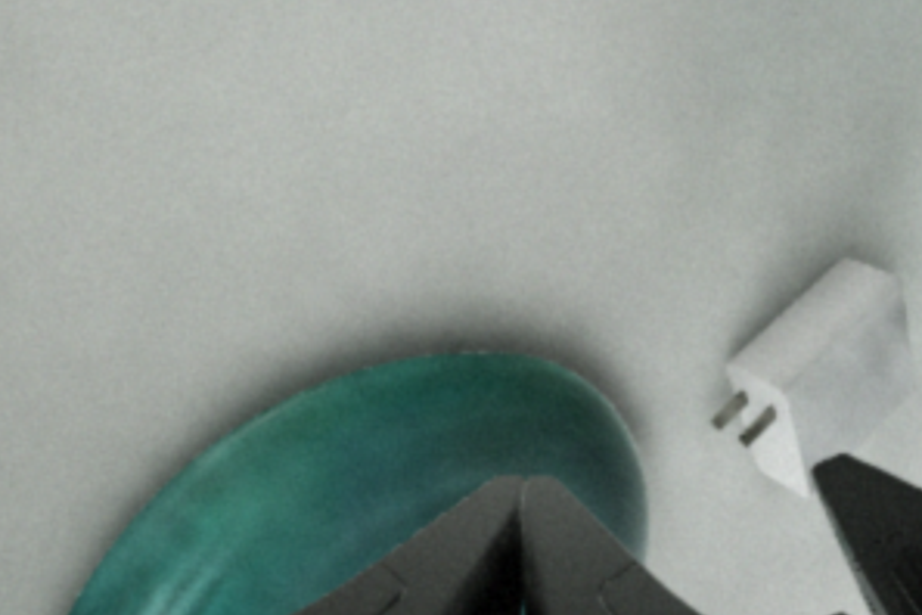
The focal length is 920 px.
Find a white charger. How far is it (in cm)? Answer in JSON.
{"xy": [845, 340], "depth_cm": 30.2}
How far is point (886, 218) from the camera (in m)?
0.336
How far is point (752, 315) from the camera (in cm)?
30.9
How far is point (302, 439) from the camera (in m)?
0.204
